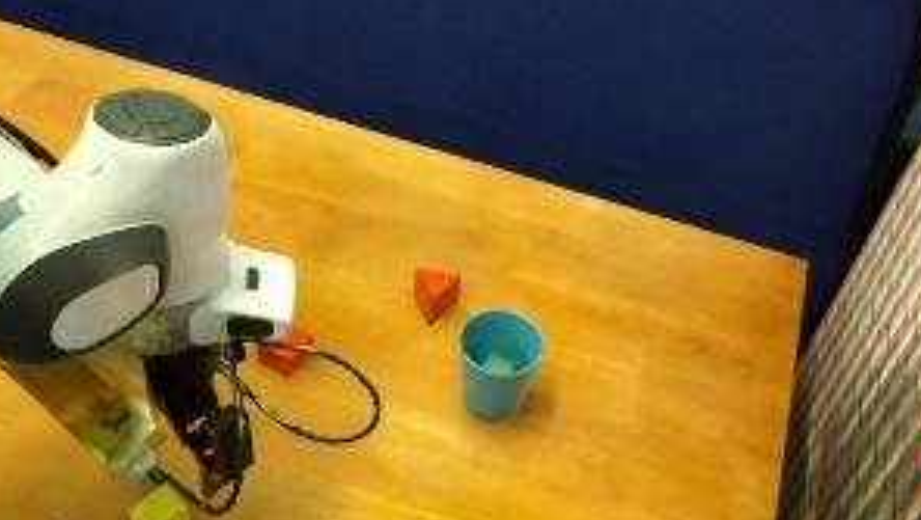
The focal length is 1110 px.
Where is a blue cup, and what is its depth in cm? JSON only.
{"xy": [508, 328], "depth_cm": 103.7}
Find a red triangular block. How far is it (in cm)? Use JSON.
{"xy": [446, 288], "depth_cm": 109.8}
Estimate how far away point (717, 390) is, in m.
1.105
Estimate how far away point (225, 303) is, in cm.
74.6
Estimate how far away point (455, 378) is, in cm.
106.4
